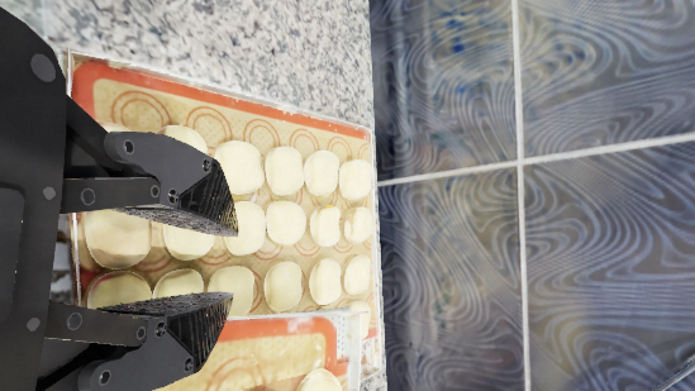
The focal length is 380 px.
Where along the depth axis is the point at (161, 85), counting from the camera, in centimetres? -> 36.0 centimetres
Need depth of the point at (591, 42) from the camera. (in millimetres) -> 414 millimetres
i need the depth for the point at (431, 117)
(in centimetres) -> 54.9 centimetres
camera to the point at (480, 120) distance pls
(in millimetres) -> 496 millimetres
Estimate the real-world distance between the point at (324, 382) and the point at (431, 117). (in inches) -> 15.5 inches
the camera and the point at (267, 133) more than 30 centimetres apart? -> yes
